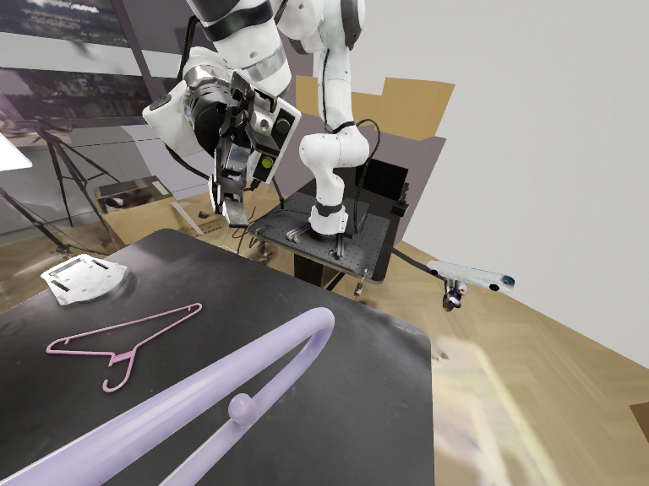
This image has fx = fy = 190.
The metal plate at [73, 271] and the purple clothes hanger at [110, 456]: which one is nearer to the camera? the purple clothes hanger
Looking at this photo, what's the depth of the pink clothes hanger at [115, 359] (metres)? 0.535 metres
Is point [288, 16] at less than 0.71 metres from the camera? yes
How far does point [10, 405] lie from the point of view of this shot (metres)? 0.454 metres
